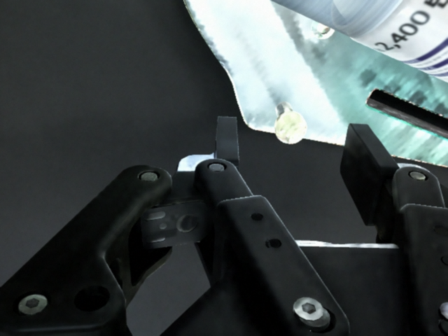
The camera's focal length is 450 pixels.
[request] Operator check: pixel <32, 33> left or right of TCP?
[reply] left
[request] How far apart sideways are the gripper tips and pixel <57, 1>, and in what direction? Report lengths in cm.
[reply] left 10.1
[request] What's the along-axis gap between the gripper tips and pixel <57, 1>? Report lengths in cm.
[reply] 6.5
